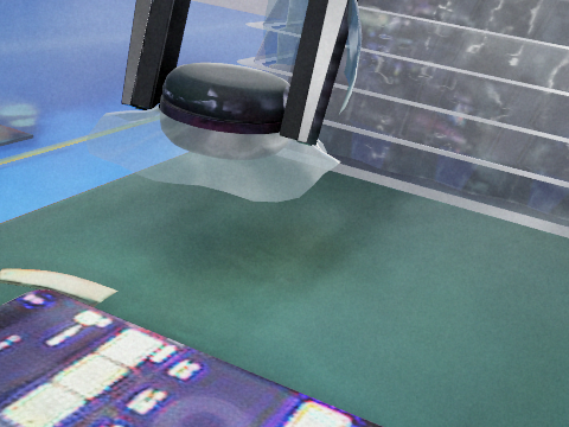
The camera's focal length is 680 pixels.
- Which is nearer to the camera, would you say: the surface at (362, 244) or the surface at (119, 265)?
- the surface at (119, 265)
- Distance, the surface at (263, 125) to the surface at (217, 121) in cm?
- 1.9 cm
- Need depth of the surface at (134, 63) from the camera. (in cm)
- 28.4 cm
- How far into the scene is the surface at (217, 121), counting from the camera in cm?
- 26.8 cm
